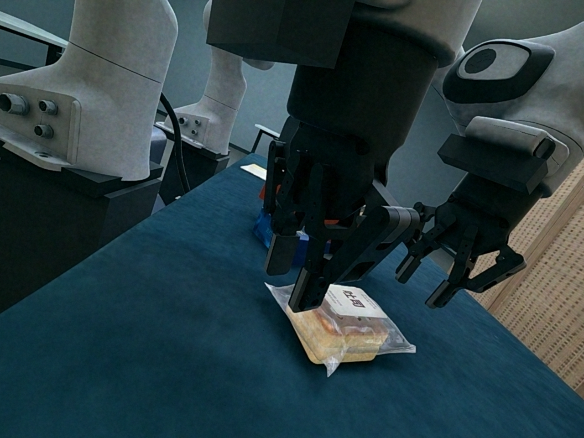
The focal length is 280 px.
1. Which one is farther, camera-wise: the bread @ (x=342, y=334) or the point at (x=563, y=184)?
the point at (x=563, y=184)
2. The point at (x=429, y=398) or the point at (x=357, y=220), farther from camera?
the point at (x=429, y=398)
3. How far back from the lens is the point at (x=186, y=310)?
24.1 centimetres
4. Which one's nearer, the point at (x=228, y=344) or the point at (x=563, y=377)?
the point at (x=228, y=344)
